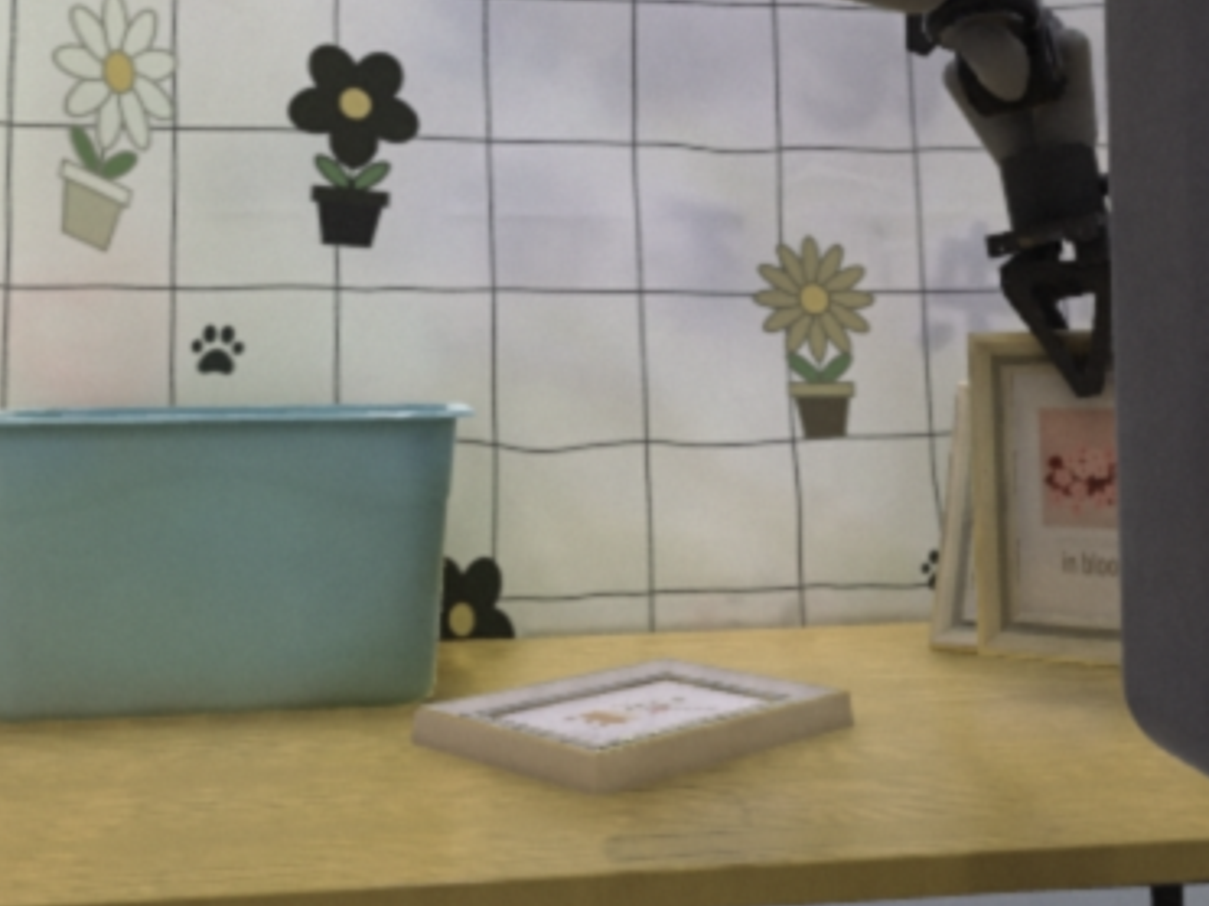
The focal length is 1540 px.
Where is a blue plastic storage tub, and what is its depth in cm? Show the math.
Location: (291, 513)
Opposite edges: (201, 407), (206, 716)
Size in pixels = sqrt((206 - 201)**2 + (716 - 407)**2) = 309 px
True size ~ 17.9 cm
Distance = focal length * true size / size in pixels = 1540 * 17.9 / 309 = 89.2 cm
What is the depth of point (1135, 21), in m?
0.459
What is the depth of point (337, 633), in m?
0.904
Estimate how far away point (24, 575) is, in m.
0.878
